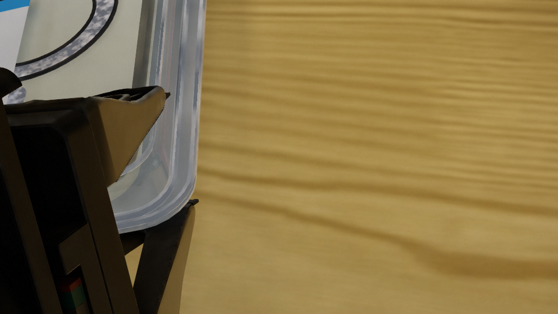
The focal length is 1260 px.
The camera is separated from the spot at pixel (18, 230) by 23.7 cm.
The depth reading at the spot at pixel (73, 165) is 25.2 cm.
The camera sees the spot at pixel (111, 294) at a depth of 26.1 cm.
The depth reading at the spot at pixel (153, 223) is 32.5 cm.
